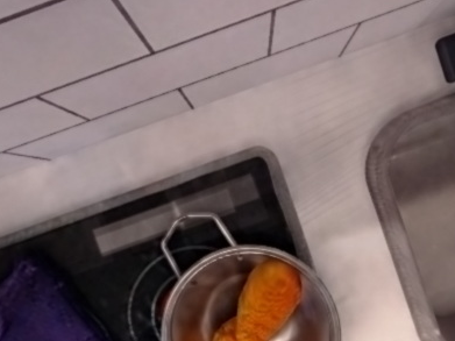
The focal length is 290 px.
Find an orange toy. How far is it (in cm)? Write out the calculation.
Pixel: (271, 306)
Endpoints: (238, 299), (283, 324)
Span in the image = √((283 − 238)² + (324 − 299)²) = 51 px
True span ≈ 2.8 cm
Depth = focal length × true span ÷ span in the image = 290 × 2.8 ÷ 51 = 15.9 cm
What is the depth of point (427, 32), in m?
0.181
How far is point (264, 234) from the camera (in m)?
0.184
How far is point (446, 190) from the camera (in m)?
0.241
